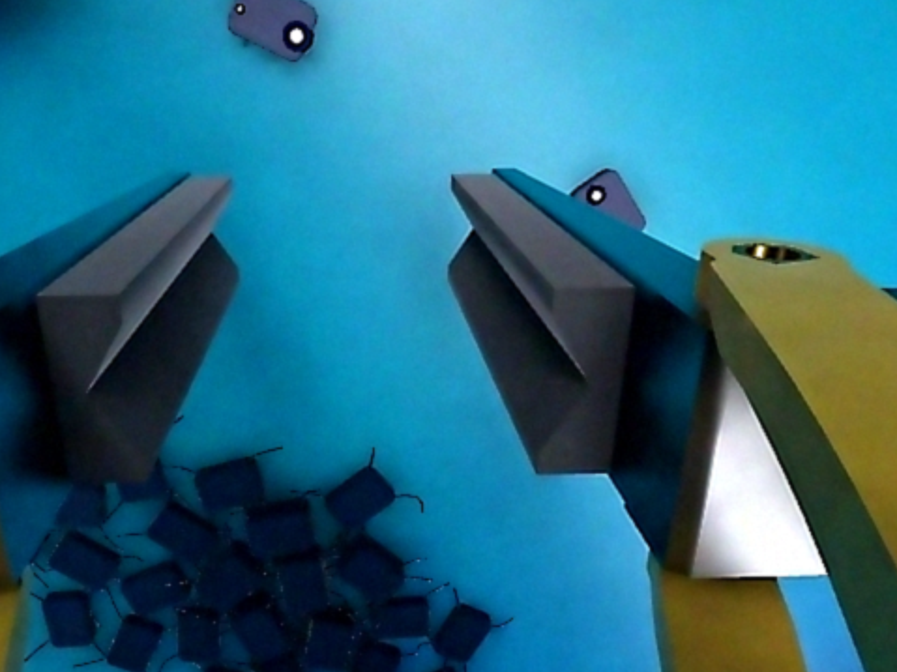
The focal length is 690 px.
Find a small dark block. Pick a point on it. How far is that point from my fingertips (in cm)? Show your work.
Where the fingertips would meet: at (342, 227), depth ≈ 13.0 cm
Small dark block: at (289, 40), depth ≈ 15.8 cm
Ahead = object depth - fingertip depth = 15.8 - 13.0 = 2.8 cm
Right of the fingertips ≈ -1.3 cm
Down from the fingertips ≈ -4.7 cm
Total distance = sqrt(ahead^2 + right^2 + down^2) = sqrt(2.8^2 + (-1.3)^2 + (-4.7)^2) = 5.6 cm
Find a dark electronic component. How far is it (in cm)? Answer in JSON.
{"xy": [362, 568], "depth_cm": 20.1}
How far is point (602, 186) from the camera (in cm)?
17.1
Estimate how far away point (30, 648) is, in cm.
21.8
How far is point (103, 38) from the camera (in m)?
0.161
